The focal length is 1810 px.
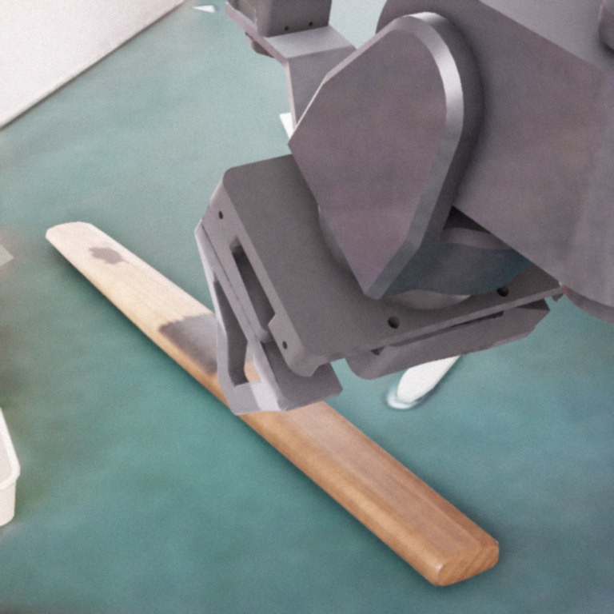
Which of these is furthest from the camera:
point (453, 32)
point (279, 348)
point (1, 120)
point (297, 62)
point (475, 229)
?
point (1, 120)

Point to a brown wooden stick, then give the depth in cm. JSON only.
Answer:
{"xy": [380, 509], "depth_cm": 58.6}

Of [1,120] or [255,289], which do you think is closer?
[255,289]

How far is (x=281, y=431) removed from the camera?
0.628 meters

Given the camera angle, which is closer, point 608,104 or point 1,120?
point 608,104

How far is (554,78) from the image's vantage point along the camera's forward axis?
1.392ft

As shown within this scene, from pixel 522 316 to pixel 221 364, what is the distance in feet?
0.341

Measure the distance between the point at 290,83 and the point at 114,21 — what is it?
434mm

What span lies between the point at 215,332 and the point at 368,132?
22.1cm

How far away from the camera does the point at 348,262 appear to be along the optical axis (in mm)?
504

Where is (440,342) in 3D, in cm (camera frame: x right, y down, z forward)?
(4.1, 1.1, 55.3)

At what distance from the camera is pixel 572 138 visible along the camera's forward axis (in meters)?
0.424

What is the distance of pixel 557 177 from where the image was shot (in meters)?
0.432

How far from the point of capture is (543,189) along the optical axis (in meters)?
0.438

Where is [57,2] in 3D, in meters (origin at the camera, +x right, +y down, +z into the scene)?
(-0.126, -0.154, 0.916)

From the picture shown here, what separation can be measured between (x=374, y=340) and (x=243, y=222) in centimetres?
5.1

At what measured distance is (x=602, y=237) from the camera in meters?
0.426

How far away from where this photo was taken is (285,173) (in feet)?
1.766
